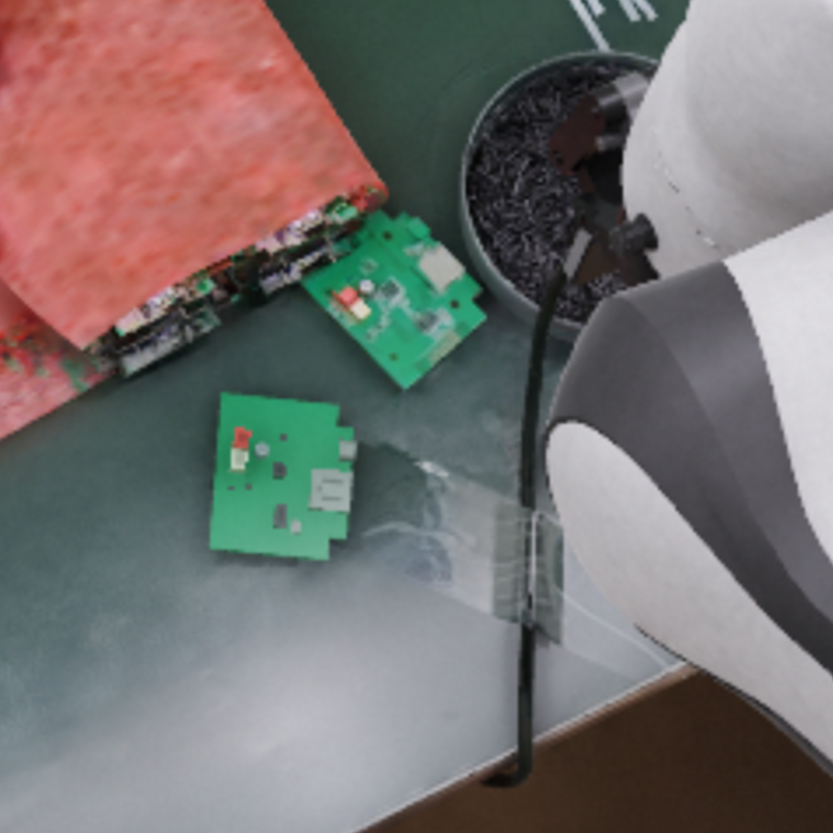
The real-world width of the green circuit board at 271,463 is close to 0.05 m.
Width-wise, the circuit board at 425,288 comes in at 0.05 m.
The distance between the lens and the circuit board at 425,288 is 1.73 m.
